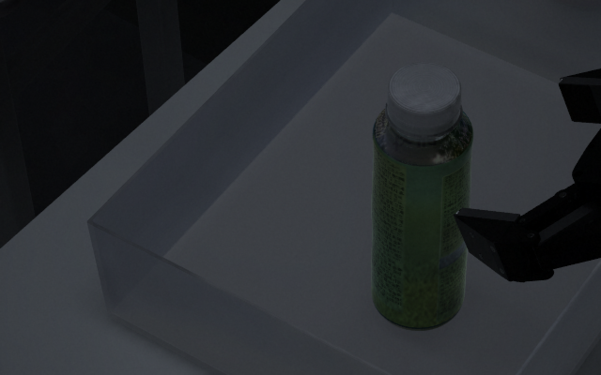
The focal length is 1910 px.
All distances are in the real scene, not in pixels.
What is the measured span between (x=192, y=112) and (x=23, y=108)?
1134 millimetres

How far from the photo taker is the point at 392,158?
103.3 cm

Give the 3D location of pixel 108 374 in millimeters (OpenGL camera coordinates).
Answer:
(-114, -111, -1130)

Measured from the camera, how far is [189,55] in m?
2.431

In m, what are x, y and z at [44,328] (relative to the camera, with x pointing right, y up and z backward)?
(-0.155, -0.086, -1.154)

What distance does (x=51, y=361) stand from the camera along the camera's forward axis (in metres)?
1.137

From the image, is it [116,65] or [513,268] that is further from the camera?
[116,65]

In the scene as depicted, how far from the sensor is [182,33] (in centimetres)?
245.9

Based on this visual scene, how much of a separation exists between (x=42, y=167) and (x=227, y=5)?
0.357 metres

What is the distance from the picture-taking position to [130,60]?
2.427 metres

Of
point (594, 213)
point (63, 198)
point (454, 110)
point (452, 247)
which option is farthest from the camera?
point (63, 198)

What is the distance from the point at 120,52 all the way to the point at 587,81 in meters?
1.459

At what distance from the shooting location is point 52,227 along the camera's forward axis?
1.209 m

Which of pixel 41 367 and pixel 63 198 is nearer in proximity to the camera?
pixel 41 367

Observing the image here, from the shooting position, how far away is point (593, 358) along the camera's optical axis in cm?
112.8

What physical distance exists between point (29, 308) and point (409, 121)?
11.45 inches

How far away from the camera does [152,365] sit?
1.133 m
